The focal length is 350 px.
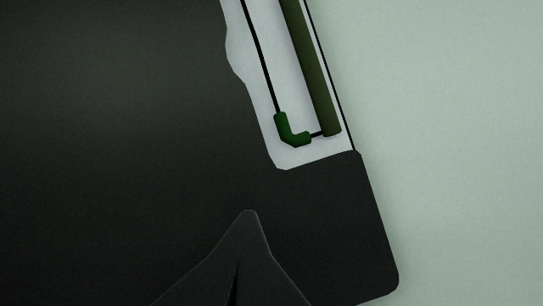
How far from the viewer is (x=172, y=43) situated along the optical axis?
5.89 inches

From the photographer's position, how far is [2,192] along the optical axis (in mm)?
148

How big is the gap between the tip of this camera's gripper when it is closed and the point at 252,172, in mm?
32

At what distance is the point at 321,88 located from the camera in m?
0.151

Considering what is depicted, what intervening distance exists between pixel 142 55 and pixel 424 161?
0.440 feet

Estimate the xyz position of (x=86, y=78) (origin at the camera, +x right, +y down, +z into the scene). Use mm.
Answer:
(-78, -31, 149)

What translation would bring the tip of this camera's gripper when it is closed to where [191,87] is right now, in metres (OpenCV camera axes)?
(-0.026, -0.052, 0.028)

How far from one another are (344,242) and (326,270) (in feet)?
0.046

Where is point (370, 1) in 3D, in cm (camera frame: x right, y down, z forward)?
(4.8, -7.4, 17.1)

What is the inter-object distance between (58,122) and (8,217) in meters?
0.044

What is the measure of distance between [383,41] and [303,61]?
4.6 cm

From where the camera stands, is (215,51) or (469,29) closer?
(215,51)

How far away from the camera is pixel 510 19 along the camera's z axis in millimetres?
170

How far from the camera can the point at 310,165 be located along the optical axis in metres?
0.149

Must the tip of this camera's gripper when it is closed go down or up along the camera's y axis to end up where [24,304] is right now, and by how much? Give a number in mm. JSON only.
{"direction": "down", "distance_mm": 39}

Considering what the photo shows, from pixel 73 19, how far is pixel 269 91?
88 millimetres

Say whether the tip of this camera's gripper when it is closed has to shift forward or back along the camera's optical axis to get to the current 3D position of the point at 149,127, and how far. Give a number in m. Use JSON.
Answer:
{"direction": "forward", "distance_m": 0.028}

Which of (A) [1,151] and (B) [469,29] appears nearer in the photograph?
(A) [1,151]

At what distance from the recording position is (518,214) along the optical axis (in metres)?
0.160

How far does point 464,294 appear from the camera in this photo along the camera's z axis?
15.7cm

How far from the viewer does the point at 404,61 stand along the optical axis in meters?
0.168

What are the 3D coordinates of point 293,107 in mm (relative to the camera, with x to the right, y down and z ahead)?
(10, -20, 156)

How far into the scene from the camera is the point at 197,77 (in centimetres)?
14.9
